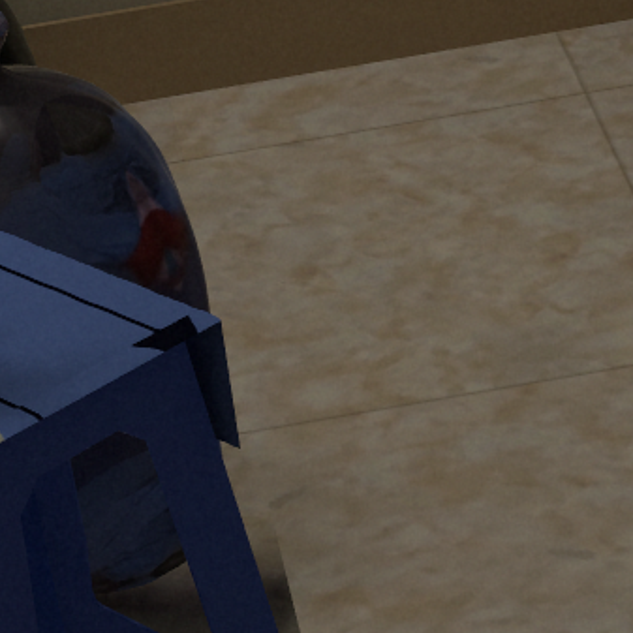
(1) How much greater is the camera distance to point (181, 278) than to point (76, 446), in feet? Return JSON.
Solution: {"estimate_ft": 1.5}
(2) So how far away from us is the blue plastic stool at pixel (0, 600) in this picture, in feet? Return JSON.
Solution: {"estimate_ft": 8.8}
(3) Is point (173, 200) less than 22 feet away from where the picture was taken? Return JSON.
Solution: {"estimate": true}
